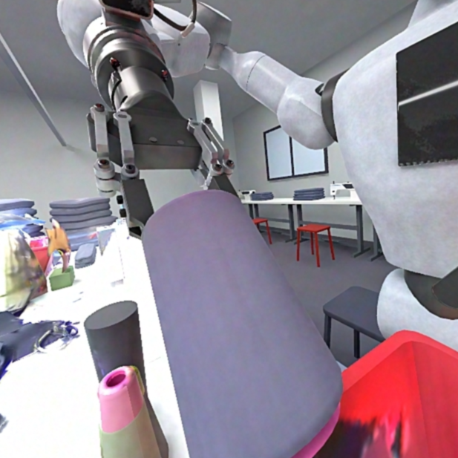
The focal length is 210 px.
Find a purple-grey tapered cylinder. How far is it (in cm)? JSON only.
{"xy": [252, 321], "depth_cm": 7.3}
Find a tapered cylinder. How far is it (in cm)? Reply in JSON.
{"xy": [118, 427], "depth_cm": 15.2}
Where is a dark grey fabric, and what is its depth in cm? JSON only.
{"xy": [27, 336], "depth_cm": 47.1}
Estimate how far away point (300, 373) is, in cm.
6.7
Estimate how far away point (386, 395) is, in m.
0.17
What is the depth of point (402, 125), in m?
0.26
